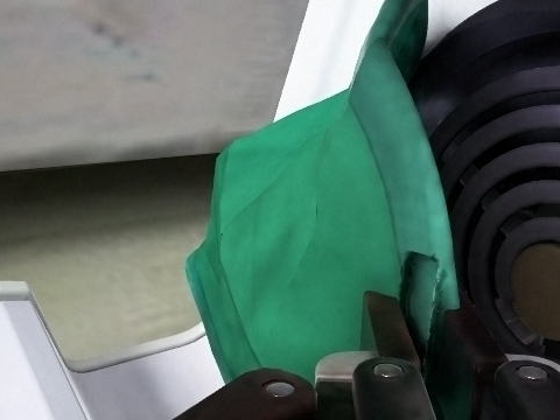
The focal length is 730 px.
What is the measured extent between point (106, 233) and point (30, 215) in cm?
6.8

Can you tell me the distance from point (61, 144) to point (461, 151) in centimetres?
37.8

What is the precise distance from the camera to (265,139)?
252 mm

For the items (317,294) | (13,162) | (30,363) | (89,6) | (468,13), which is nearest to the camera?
(317,294)

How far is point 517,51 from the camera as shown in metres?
0.241

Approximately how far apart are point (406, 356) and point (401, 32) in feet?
0.281

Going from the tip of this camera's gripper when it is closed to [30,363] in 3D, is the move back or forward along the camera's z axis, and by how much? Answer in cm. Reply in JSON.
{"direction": "forward", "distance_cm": 12.6}

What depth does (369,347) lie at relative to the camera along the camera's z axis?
150 mm

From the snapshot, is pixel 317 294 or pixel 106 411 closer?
pixel 317 294

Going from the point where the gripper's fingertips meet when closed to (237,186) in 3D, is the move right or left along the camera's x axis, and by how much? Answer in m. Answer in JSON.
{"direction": "left", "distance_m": 0.044}

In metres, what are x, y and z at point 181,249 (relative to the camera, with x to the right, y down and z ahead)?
(-0.091, 0.036, 0.671)

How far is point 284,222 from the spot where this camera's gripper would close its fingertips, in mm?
46

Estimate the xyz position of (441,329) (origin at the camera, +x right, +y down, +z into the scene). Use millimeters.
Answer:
(35, 26, 155)

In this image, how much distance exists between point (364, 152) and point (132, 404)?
0.255m

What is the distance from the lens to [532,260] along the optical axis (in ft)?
0.756

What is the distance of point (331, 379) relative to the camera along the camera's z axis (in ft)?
0.427

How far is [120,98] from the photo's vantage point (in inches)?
21.74

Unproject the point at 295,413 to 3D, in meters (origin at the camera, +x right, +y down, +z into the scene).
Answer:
(0.002, 0.031, 0.110)

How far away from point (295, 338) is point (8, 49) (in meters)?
0.378

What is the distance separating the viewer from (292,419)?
109 millimetres

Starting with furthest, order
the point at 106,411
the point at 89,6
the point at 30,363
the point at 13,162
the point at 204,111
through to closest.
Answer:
the point at 204,111, the point at 13,162, the point at 89,6, the point at 106,411, the point at 30,363

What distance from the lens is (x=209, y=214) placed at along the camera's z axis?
2.387 ft

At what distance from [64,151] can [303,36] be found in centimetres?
29.7

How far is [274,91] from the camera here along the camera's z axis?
0.631 m

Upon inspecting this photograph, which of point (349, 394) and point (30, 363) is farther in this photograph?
point (30, 363)

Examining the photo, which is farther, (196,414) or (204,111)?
(204,111)

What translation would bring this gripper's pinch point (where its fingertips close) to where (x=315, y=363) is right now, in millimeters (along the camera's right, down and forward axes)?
(-21, 11, 15)
